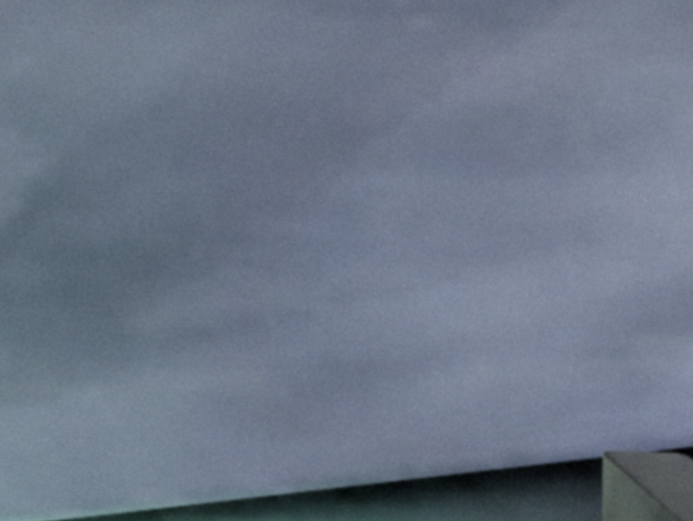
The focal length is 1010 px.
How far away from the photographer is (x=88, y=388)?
0.344 feet

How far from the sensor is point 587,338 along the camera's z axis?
10.7cm

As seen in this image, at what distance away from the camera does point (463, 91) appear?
0.275ft

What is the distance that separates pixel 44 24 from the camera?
75 millimetres

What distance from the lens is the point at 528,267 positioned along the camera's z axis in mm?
99

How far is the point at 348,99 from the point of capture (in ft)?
0.272

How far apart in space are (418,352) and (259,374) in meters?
0.017

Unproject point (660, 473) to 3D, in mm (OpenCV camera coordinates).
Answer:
(26, 17, 90)

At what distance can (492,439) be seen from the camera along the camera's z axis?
118 mm

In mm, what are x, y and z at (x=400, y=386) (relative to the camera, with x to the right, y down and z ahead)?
(5, 13, 110)

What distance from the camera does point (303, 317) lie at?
10.1 centimetres

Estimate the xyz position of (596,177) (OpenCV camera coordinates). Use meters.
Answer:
(0.022, -0.008, 0.092)

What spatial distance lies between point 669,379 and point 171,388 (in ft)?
0.173

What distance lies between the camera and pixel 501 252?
9.7 cm

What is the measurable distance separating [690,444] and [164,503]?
0.061 m

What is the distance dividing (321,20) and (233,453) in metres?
0.056

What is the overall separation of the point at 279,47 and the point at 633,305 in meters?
0.047
